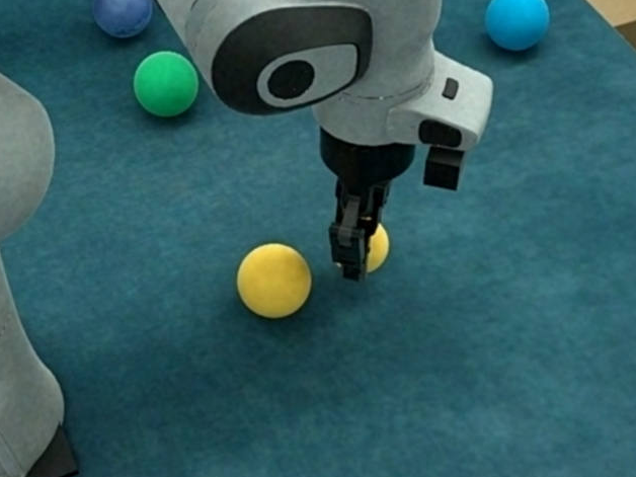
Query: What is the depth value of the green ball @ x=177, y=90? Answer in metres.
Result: 1.158 m
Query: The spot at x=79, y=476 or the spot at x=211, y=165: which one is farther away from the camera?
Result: The spot at x=211, y=165
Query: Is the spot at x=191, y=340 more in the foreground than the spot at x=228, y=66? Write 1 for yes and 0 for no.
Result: 0
